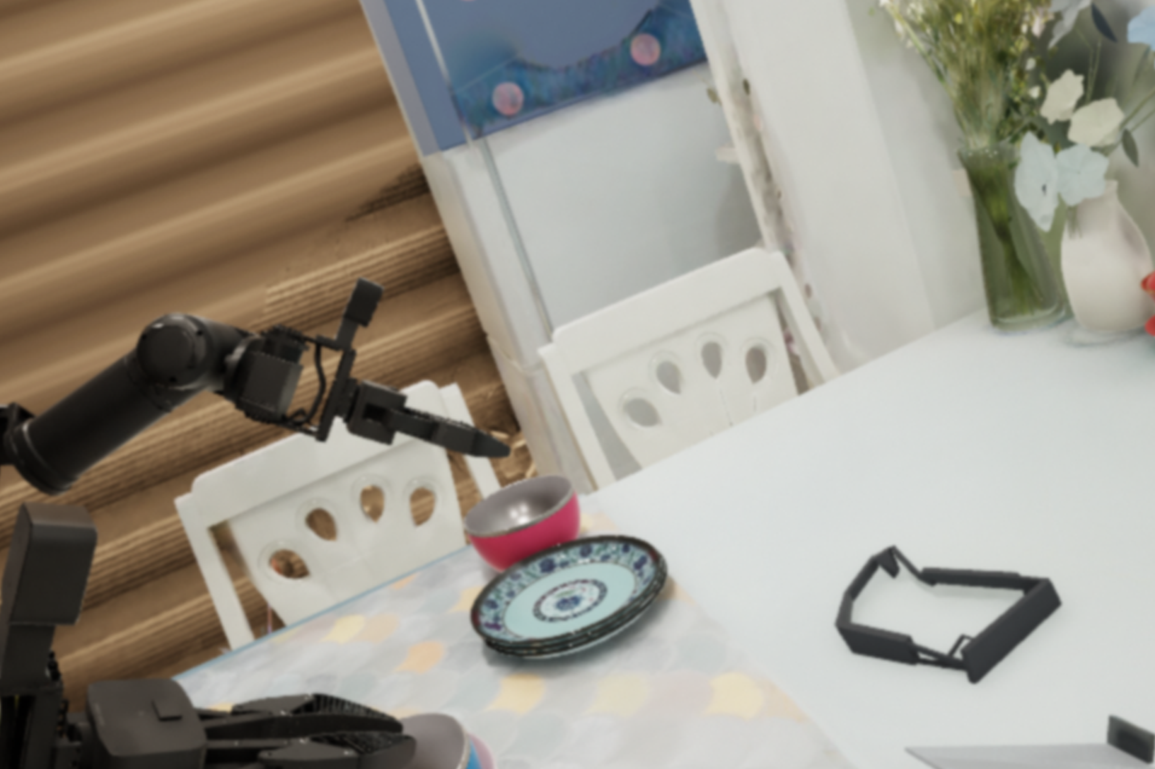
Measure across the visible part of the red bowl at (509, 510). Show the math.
Actual size: about 12.0 cm
Edge pixels: (470, 543), (578, 496)
Apparent size = sqrt((578 - 470)^2 + (543 - 496)^2) = 118 px
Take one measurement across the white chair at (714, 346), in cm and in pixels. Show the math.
Actual size: about 37.9 cm
Edge pixels: (563, 415), (806, 305)
Apparent size = sqrt((806 - 563)^2 + (415 - 305)^2) = 267 px
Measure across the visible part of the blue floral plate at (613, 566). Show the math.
Actual size: about 17.9 cm
Edge pixels: (472, 628), (658, 554)
Apparent size = sqrt((658 - 472)^2 + (628 - 554)^2) = 200 px
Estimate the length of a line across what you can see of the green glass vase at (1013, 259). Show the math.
Actual size: about 22.3 cm
Edge pixels: (985, 146), (1030, 328)
Apparent size = sqrt((1030 - 985)^2 + (328 - 146)^2) = 187 px
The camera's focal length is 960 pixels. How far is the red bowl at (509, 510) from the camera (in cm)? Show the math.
Depth = focal length * actual size / apparent size = 960 * 12.0 / 118 = 97.6 cm
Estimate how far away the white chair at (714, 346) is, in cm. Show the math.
Depth = focal length * actual size / apparent size = 960 * 37.9 / 267 = 136.3 cm
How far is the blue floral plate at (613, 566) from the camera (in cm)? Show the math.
Depth = focal length * actual size / apparent size = 960 * 17.9 / 200 = 85.9 cm
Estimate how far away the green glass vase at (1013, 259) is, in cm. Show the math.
Depth = focal length * actual size / apparent size = 960 * 22.3 / 187 = 114.5 cm
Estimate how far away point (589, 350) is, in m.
1.283
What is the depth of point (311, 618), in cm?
107.3
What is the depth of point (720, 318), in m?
1.330
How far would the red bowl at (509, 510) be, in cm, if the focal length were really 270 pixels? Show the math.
Depth = focal length * actual size / apparent size = 270 * 12.0 / 118 = 27.5 cm
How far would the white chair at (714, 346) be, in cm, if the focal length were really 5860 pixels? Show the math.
Depth = focal length * actual size / apparent size = 5860 * 37.9 / 267 = 831.8 cm
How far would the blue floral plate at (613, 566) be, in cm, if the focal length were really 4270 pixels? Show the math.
Depth = focal length * actual size / apparent size = 4270 * 17.9 / 200 = 382.2 cm
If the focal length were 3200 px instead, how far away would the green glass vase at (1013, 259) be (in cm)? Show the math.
Depth = focal length * actual size / apparent size = 3200 * 22.3 / 187 = 381.6 cm
